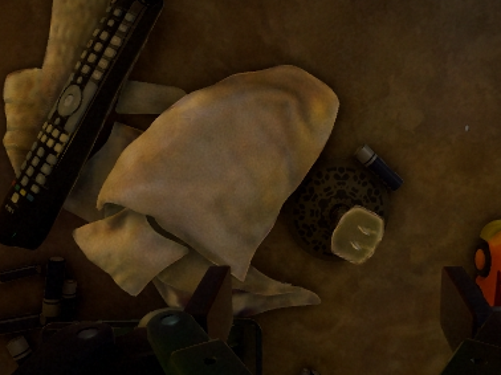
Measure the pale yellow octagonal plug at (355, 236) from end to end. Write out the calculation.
Actual size ~ 4.0 cm
Endpoints: (345, 259), (369, 210)
Size in pixels = sqrt((369 - 345)**2 + (259 - 210)**2) = 55 px
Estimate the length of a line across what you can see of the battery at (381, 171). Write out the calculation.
Actual size ~ 5.1 cm
Endpoints: (357, 147), (398, 187)
Size in pixels = sqrt((398 - 357)**2 + (187 - 147)**2) = 57 px
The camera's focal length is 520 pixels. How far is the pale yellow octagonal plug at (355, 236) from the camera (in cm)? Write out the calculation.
Depth = focal length * actual size / size in pixels = 520 * 4.0 / 55 = 37.8 cm
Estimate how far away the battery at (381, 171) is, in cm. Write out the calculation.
Depth = focal length * actual size / size in pixels = 520 * 5.1 / 57 = 46.5 cm
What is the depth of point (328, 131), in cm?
44.6
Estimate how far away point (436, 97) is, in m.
0.466
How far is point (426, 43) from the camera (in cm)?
45.7
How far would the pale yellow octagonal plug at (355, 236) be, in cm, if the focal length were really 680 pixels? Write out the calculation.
Depth = focal length * actual size / size in pixels = 680 * 4.0 / 55 = 49.5 cm
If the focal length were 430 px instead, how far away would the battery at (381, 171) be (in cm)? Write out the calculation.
Depth = focal length * actual size / size in pixels = 430 * 5.1 / 57 = 38.5 cm
